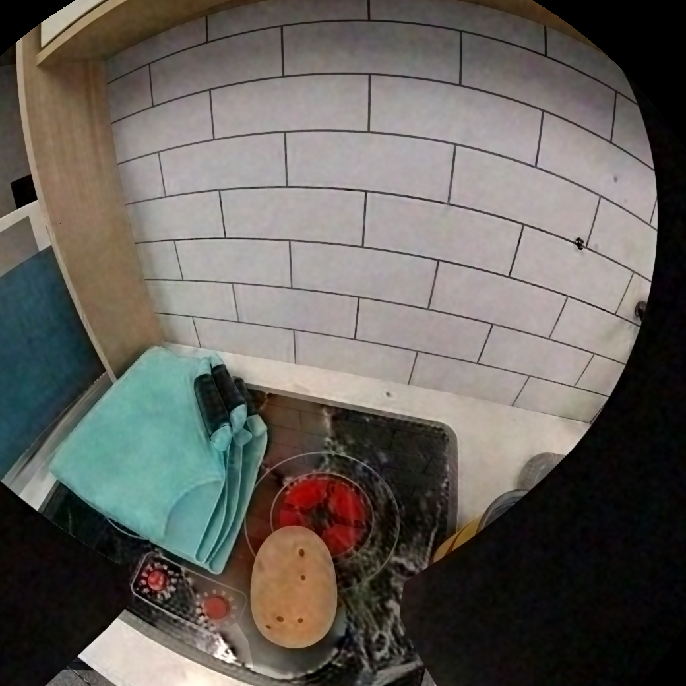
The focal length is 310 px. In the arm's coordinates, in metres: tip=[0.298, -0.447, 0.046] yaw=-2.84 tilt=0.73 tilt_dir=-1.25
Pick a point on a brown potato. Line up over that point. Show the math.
Brown potato: at (292, 594)
Where the gripper would land: (278, 614)
Offset right in the picture ≈ 0.006 m
Offset up in the picture ≈ 0.009 m
Picture right, in the arm's axes = (cos(yaw), sin(yaw)) = (cos(-2.84), sin(-2.84)) = (-0.955, -0.297)
Picture up, in the arm's axes = (-sin(yaw), cos(yaw)) = (0.297, -0.955)
Move = offset right × picture right + offset up × picture up = 0.006 × (-0.955, -0.297) + 0.009 × (0.297, -0.955) = (-0.003, -0.010) m
Target = tip + move = (0.298, -0.447) + (-0.003, -0.010) = (0.295, -0.457) m
Distance to move = √((-0.003)² + (-0.010)²) = 0.010 m
Already lined up (within 0.02 m)? 0.010 < 0.02, so yes
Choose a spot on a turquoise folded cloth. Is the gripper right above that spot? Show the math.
Turquoise folded cloth: at (188, 414)
Where the gripper would land: (278, 614)
Offset right in the picture ≈ -0.068 m
Offset up in the picture ≈ 0.119 m
Picture right, in the arm's axes = (cos(yaw), sin(yaw)) = (cos(-2.84), sin(-2.84)) = (-0.955, -0.297)
Picture up, in the arm's axes = (-sin(yaw), cos(yaw)) = (0.297, -0.955)
Move = offset right × picture right + offset up × picture up = -0.068 × (-0.955, -0.297) + 0.119 × (0.297, -0.955) = (0.100, -0.093) m
Target = tip + move = (0.298, -0.447) + (0.100, -0.093) = (0.398, -0.540) m
Distance to move = √(0.100² + (-0.093)²) = 0.137 m
Lined up (within 0.02 m)? 0.137 ≥ 0.02, so no
